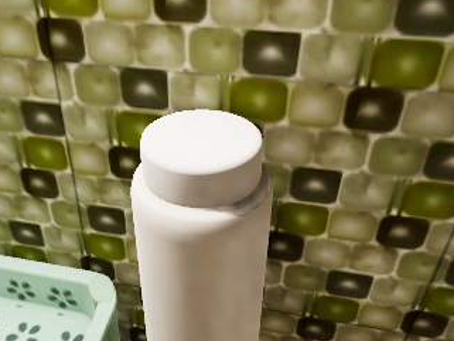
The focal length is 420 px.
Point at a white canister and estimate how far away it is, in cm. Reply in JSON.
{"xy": [185, 253], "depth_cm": 21.2}
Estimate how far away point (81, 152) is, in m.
0.288
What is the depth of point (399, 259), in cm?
27.9
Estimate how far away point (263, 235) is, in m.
0.227
